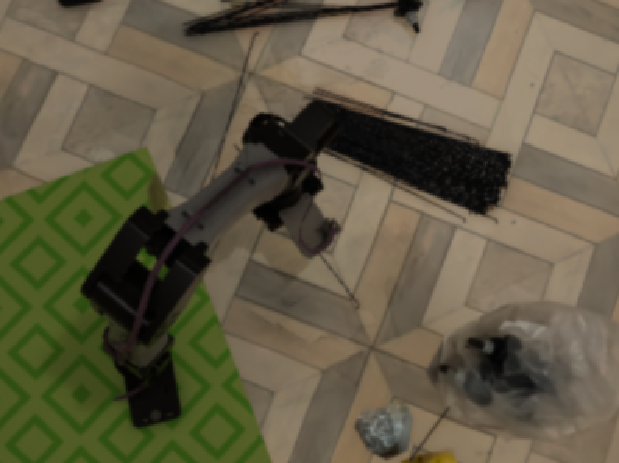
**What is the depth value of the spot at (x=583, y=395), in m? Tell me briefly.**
Close to 1.20m.

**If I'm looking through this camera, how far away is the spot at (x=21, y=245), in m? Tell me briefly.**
Close to 1.25m.

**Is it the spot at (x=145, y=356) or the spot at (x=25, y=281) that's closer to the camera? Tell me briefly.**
The spot at (x=145, y=356), by the look of it.

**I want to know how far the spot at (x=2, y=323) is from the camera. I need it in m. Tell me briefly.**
Estimated at 1.24m.

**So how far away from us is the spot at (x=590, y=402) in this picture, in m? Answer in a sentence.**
It's 1.21m away.

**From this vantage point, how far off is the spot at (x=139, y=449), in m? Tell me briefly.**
Around 1.21m.

